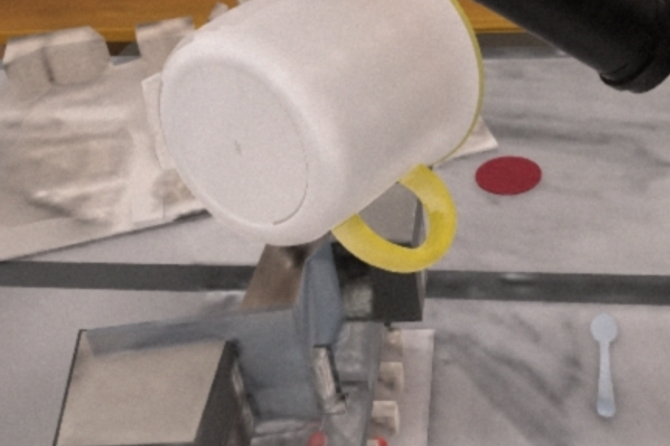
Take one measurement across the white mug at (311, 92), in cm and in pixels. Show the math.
Real size ≈ 12.4 cm
Edge pixels: (166, 61), (474, 127)
Apparent size = √((474 − 166)² + (127 − 61)²) = 315 px
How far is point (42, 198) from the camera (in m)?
1.177
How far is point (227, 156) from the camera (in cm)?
30.0
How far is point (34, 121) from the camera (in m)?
1.373
